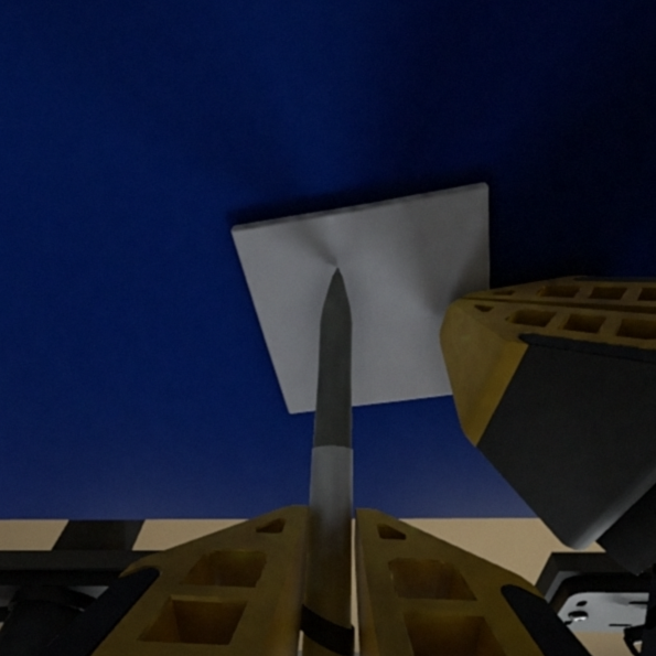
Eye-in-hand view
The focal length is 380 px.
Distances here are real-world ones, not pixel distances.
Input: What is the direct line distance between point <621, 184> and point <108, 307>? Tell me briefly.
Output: About 168 millimetres apart.
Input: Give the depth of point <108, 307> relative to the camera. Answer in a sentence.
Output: The depth is 140 millimetres.
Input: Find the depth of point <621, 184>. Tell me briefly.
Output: 106 millimetres or so.
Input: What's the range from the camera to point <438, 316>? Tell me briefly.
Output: Roughly 130 millimetres from the viewpoint.
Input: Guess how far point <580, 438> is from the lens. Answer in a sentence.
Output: The camera is 83 millimetres from point <580, 438>.
